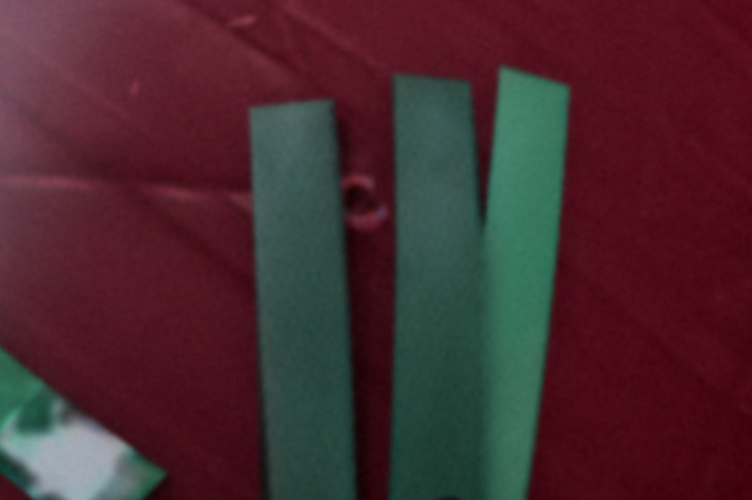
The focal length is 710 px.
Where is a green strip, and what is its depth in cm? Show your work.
Location: (317, 255)
Opposite edges: (259, 447), (352, 444)
Apparent span = sqrt((352 - 259)^2 + (447 - 444)^2) = 93 px
Actual span ≈ 1.6 cm
Distance = focal length * actual span / apparent span = 710 * 1.6 / 93 = 12.2 cm
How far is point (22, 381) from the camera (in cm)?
11.3
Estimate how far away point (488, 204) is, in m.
0.131
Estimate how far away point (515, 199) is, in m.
0.132
